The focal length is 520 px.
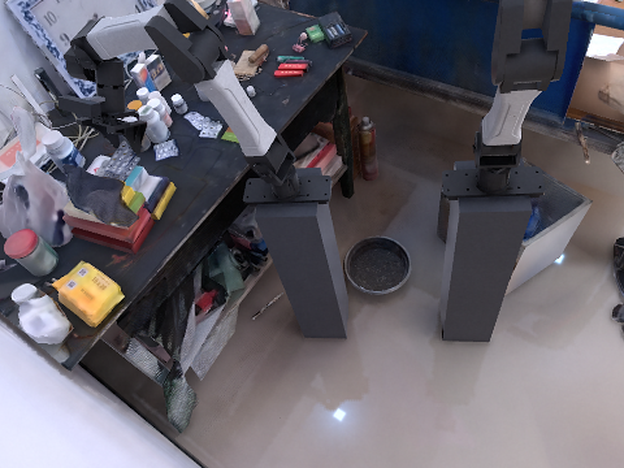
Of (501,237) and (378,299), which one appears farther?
(378,299)

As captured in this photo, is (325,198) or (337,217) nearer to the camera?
(325,198)

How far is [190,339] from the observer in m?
1.485

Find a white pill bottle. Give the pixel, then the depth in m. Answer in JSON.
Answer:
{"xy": [157, 128], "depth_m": 1.309}

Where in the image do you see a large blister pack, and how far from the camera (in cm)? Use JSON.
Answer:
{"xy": [120, 160], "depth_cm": 117.2}

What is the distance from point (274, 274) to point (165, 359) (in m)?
0.522

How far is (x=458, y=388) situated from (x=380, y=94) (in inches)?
51.79

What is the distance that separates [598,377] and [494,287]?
0.490m

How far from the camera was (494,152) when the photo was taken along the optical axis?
1027 mm

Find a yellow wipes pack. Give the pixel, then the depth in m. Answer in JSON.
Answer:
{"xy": [98, 298], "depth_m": 1.067}

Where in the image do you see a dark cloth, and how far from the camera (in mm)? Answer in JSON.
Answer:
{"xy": [107, 198], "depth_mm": 1059}

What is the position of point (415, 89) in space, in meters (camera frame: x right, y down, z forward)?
(0.315, -0.443, 1.615)

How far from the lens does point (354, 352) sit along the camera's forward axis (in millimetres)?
1687

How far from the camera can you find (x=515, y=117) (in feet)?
2.943

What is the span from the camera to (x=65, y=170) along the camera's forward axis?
109.7 cm

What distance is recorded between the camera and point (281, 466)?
60.19 inches

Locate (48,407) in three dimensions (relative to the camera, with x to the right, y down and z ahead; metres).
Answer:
(-0.308, 0.203, 0.600)

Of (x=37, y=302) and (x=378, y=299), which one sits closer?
(x=37, y=302)

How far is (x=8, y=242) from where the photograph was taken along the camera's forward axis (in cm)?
111.1

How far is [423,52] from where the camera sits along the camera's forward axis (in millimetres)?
1514

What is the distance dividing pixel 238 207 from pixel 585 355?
110.6 cm
